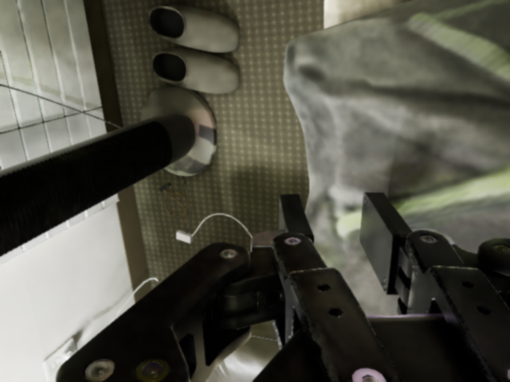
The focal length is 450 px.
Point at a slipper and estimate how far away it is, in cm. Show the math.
Pixel: (169, 19)
Edges: (147, 17), (239, 38)
Size in pixels = sqrt((239 - 147)^2 + (38 - 17)^2) = 94 px
True size: about 27.9 cm
Distance = focal length * true size / size in pixels = 450 * 27.9 / 94 = 133.6 cm
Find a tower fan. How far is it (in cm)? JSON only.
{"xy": [152, 142], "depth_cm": 115.8}
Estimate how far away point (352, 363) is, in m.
0.07
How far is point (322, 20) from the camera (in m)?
1.16
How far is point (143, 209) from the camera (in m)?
1.62
